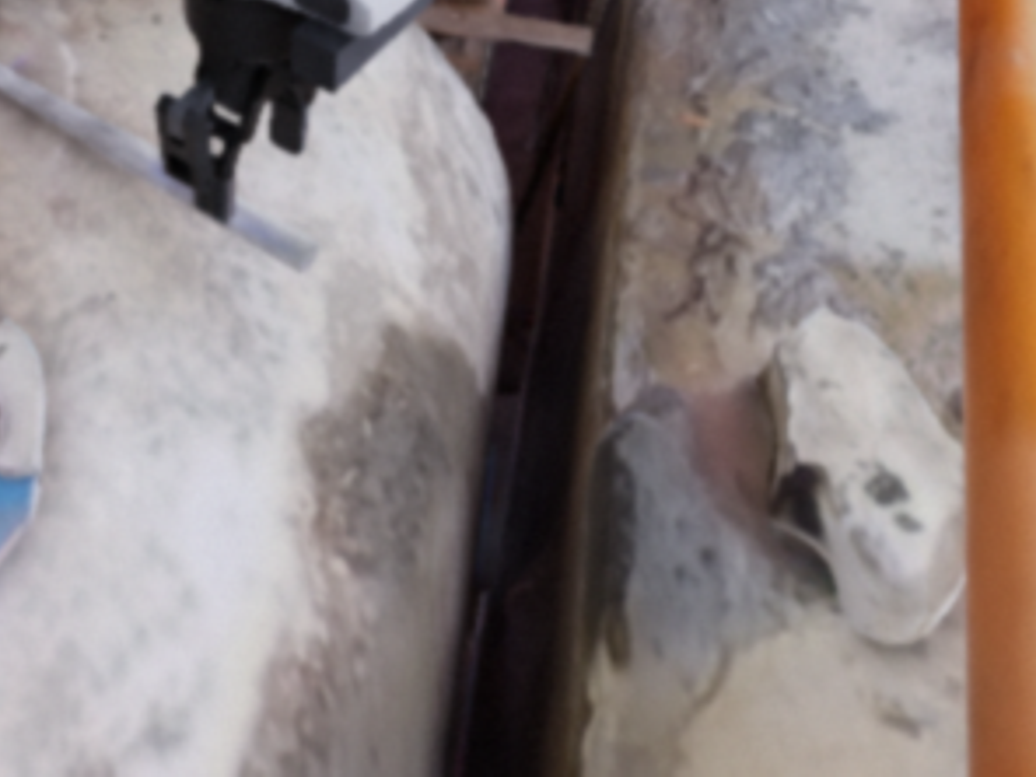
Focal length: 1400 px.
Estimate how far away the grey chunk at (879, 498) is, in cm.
90.7
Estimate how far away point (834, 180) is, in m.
1.162
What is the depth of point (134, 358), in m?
0.810
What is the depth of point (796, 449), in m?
0.889
